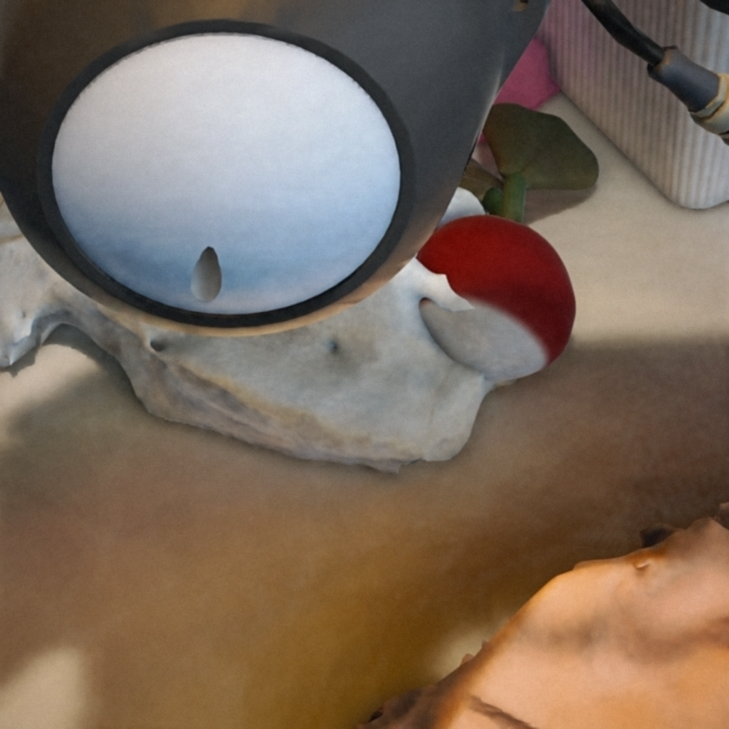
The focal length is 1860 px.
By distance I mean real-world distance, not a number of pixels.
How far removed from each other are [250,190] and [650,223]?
60.1 cm

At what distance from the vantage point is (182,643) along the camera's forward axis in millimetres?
767

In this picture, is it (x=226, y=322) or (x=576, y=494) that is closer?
(x=226, y=322)

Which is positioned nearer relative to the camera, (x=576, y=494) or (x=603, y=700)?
(x=603, y=700)

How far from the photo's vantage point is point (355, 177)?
362 millimetres

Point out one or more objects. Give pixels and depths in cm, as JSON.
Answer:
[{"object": "red radish plush toy", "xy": [538, 281], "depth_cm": 82.5}]

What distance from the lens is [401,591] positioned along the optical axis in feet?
2.571

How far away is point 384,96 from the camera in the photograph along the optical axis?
354 mm

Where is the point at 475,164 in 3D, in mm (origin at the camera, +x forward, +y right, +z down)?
(921, 55, -99)

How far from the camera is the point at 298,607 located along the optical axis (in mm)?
779

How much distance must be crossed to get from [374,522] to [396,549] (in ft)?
0.058

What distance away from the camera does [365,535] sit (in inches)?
31.65

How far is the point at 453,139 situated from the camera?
14.62 inches

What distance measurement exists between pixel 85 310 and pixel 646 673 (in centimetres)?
30.5

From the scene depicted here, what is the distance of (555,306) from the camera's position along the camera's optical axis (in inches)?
32.73

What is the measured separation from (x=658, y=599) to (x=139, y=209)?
39.9 cm

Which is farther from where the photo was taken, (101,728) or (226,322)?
(101,728)

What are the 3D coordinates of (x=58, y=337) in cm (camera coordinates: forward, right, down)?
(88.5, -14.6, -1.3)
